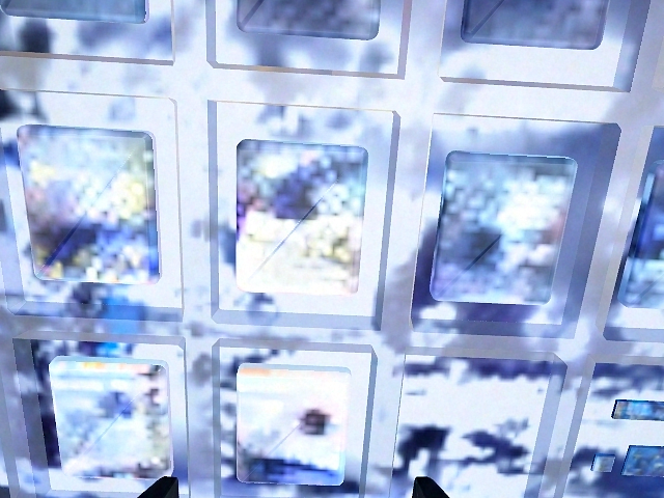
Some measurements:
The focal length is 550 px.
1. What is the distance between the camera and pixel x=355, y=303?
Its depth is about 4.8 in.
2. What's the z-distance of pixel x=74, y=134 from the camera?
Approximately 4.2 in.
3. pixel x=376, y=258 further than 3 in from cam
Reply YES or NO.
YES
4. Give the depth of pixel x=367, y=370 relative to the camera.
It's roughly 5.1 in from the lens.
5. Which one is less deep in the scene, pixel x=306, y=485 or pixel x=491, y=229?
Pixel x=491, y=229.
